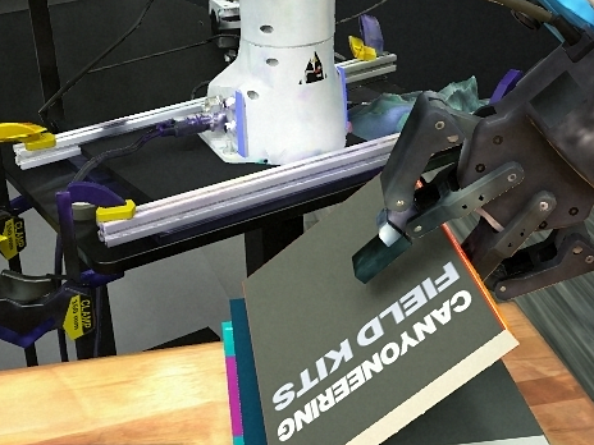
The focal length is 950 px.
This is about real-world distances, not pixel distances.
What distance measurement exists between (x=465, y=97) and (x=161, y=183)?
42.6cm

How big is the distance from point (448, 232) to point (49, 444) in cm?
28.9

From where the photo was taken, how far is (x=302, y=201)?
3.572 feet

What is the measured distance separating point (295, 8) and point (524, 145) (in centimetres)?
61.0

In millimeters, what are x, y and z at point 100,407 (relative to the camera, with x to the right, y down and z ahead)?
(-133, 125, 636)

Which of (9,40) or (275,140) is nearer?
(275,140)

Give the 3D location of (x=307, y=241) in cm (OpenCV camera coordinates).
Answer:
(0.7, 1.2, 63.6)

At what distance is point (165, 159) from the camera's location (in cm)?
114.2

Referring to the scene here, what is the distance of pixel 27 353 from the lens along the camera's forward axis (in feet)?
4.151

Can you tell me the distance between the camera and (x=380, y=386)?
474 millimetres

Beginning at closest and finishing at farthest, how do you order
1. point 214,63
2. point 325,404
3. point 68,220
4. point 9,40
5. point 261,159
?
point 325,404 < point 68,220 < point 261,159 < point 214,63 < point 9,40

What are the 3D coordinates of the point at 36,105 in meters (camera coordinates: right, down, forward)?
(-0.385, -0.173, 1.389)

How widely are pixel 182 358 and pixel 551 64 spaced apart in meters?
0.349

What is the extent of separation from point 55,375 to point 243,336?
14.6 cm

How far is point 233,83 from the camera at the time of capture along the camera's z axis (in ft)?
3.704

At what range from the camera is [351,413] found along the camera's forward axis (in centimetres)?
47.4

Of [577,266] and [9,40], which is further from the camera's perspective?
[9,40]

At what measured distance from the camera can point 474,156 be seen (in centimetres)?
48.2

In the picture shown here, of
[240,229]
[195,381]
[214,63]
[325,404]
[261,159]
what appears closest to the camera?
[325,404]

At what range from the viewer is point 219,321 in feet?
8.210

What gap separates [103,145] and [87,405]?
605mm

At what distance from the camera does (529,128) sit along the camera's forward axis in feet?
1.551

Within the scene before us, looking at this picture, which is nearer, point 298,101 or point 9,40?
point 298,101
